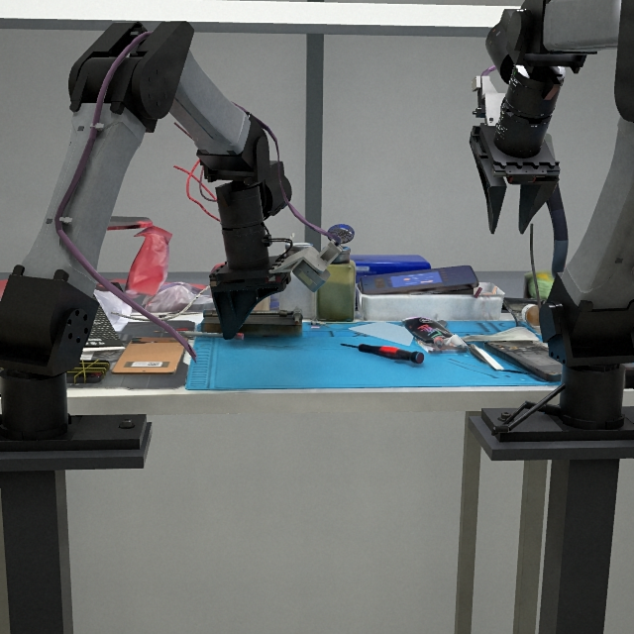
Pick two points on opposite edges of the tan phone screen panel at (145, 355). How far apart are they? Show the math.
Actual span ≈ 7.7 cm
Endpoints: (122, 355), (182, 355)
Span in pixels = 182 − 122 = 60 px
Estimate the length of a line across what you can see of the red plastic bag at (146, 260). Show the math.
Actual span ≈ 5.3 cm
Endpoints: (134, 258), (168, 264)
Span in pixels = √((168 − 134)² + (264 − 258)²) = 35 px
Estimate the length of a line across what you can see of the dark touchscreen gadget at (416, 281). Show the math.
Actual span ≈ 18.0 cm
Endpoints: (360, 288), (476, 275)
Span in pixels = √((476 − 360)² + (288 − 275)²) = 117 px
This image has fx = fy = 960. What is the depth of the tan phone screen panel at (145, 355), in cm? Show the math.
Distance = focal length × actual span ÷ span in pixels = 960 × 7.7 ÷ 60 = 123.2 cm
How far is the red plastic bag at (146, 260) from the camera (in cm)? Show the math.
Distance = focal length × actual span ÷ span in pixels = 960 × 5.3 ÷ 35 = 145.4 cm
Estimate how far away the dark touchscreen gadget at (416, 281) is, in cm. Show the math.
Distance = focal length × actual span ÷ span in pixels = 960 × 18.0 ÷ 117 = 147.7 cm
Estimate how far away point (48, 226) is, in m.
0.944
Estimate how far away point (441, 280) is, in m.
1.477
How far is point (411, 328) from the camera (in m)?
1.359
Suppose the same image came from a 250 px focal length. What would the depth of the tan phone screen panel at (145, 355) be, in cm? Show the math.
Distance = focal length × actual span ÷ span in pixels = 250 × 7.7 ÷ 60 = 32.1 cm
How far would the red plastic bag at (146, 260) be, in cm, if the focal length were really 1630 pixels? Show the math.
Distance = focal length × actual span ÷ span in pixels = 1630 × 5.3 ÷ 35 = 246.8 cm
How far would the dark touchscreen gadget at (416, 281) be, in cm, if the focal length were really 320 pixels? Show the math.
Distance = focal length × actual span ÷ span in pixels = 320 × 18.0 ÷ 117 = 49.2 cm
